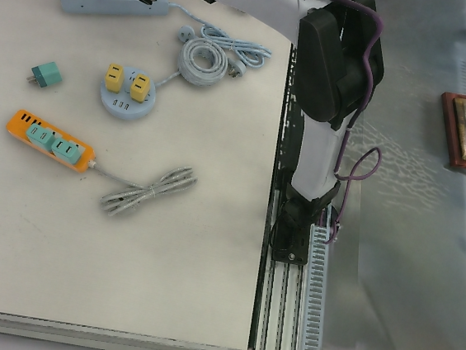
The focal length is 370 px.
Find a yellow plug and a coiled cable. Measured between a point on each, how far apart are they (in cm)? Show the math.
Yellow plug: at (116, 79), depth ≈ 71.0 cm
Coiled cable: at (188, 52), depth ≈ 79.9 cm
Difference in the image plane ≈ 15.1 cm
Depth difference = 79.9 - 71.0 = 8.9 cm
Distance = √(difference in the image plane² + depth difference²) = √(15.1² + 8.9²) = 17.5 cm
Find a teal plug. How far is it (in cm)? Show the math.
Location: (73, 153)
Opposite edges: (52, 143), (79, 159)
Size in pixels = √((79 - 52)² + (159 - 143)²) = 31 px
Physical size ≈ 5.4 cm
Depth = focal length · physical size / size in pixels = 370 · 5.4 / 31 = 64.5 cm
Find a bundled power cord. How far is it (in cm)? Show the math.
Location: (240, 44)
Opposite edges: (200, 28), (264, 60)
Size in pixels = √((264 - 200)² + (60 - 28)²) = 72 px
Physical size ≈ 16.4 cm
Depth = focal length · physical size / size in pixels = 370 · 16.4 / 72 = 84.3 cm
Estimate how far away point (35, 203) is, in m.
0.684
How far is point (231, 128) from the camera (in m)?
0.814
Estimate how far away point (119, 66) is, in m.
0.719
